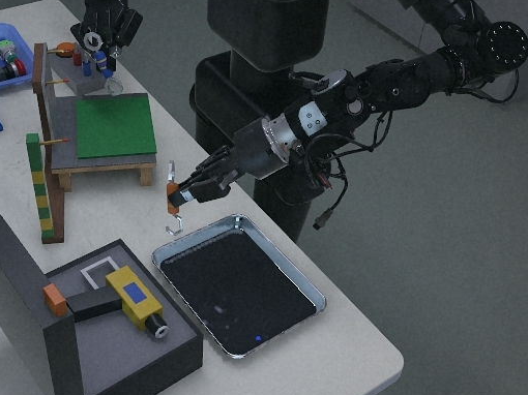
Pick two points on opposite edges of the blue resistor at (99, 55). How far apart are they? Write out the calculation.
Real size ≈ 11.4 cm
Opposite edges: (89, 33), (117, 94)
Size in the image = √((117 − 89)² + (94 − 33)²) = 67 px
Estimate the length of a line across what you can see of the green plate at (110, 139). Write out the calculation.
Real size ≈ 13.0 cm
Opposite edges: (76, 130), (152, 125)
Size in the image = √((152 − 76)² + (130 − 125)²) = 76 px
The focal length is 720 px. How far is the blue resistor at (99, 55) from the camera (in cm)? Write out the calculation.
Distance from the camera = focal length × real size ÷ size in the image = 720 × 11.4 ÷ 67 = 122.5 cm
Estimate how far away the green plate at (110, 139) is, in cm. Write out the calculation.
Distance from the camera = focal length × real size ÷ size in the image = 720 × 13.0 ÷ 76 = 123.2 cm
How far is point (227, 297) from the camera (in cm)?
108.0
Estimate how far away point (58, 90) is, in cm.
144.4
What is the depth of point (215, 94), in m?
1.421
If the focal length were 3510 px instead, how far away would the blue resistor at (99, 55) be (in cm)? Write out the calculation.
Distance from the camera = focal length × real size ÷ size in the image = 3510 × 11.4 ÷ 67 = 597.2 cm
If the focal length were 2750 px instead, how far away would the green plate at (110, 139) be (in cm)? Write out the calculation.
Distance from the camera = focal length × real size ÷ size in the image = 2750 × 13.0 ÷ 76 = 470.4 cm
